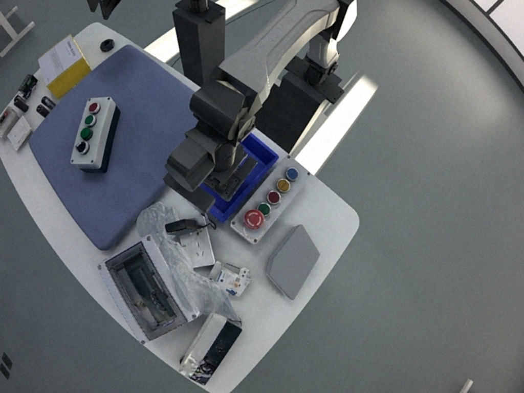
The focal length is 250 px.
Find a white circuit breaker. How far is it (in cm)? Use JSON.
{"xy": [228, 277], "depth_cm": 50.0}
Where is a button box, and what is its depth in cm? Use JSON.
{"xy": [244, 222], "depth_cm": 49.1}
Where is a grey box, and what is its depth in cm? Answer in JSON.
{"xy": [289, 268], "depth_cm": 51.2}
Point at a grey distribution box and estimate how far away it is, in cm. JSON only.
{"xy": [145, 272], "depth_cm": 43.4}
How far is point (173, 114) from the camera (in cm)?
56.7
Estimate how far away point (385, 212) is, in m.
1.420
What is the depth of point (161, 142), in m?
0.549
